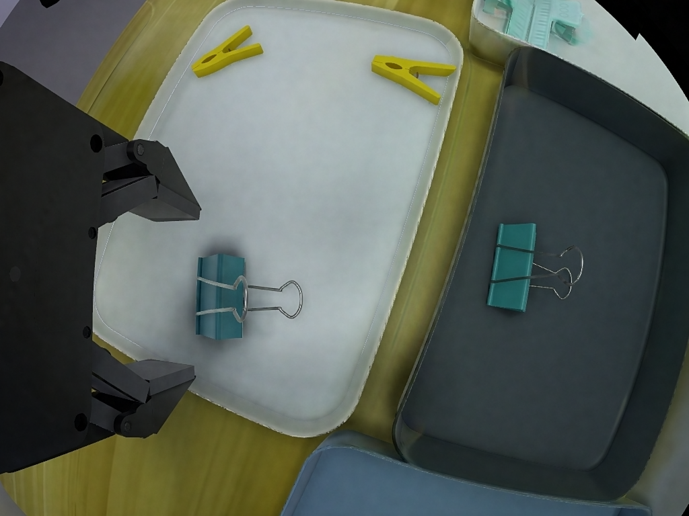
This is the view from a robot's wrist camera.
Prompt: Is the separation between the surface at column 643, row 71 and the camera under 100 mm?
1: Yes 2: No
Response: 2

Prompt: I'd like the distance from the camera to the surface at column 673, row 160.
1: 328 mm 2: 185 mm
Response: 2

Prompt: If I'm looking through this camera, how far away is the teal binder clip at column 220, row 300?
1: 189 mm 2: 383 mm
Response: 1

